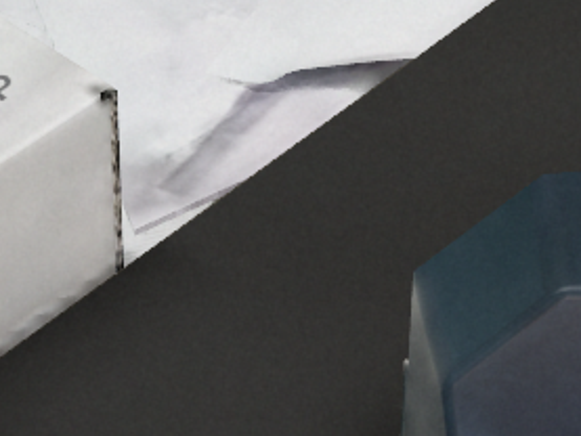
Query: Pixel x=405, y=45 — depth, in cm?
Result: Maybe 115.9 centimeters.
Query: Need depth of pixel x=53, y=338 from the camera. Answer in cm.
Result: I'd say 102.8 centimeters.
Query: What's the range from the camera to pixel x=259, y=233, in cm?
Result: Looks like 107.0 centimeters.
